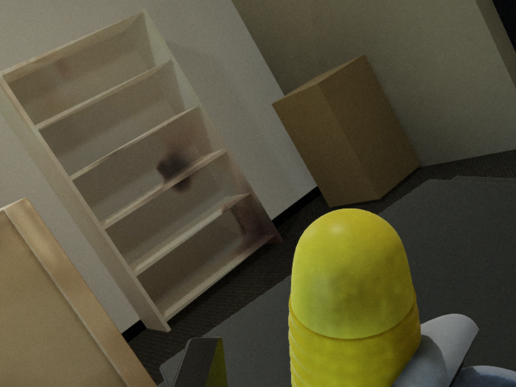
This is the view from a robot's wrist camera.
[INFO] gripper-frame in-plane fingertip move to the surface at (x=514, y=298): right 7.2 centimetres, down 9.4 centimetres
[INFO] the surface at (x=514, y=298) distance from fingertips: 19.4 centimetres
